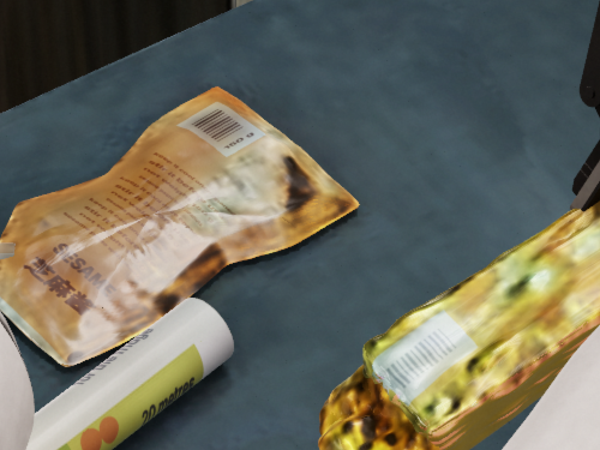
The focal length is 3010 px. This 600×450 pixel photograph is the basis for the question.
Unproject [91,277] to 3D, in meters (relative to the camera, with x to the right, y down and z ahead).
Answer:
(-0.103, 0.026, 1.491)

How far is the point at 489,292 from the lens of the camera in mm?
1208

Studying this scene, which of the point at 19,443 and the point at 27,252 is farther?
the point at 27,252

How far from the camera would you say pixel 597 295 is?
1.204 m

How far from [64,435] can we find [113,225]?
0.155m

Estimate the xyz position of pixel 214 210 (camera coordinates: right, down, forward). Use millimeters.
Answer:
(-43, -7, 1516)

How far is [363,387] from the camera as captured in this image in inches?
47.78

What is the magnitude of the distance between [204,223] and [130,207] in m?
0.040

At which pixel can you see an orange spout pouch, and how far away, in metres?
(77, 303), 1.483 metres

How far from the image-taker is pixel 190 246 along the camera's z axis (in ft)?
4.943

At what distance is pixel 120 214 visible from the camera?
1.518 meters

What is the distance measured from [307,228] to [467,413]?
0.351 meters

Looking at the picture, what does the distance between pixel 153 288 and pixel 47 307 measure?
0.175 feet

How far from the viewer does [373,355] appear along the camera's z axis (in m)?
1.197

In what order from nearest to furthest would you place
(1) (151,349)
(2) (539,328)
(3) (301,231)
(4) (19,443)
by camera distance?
(4) (19,443), (2) (539,328), (1) (151,349), (3) (301,231)

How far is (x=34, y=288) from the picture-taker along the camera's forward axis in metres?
1.490

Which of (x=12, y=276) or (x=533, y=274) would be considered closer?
(x=533, y=274)

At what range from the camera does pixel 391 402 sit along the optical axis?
1.194m
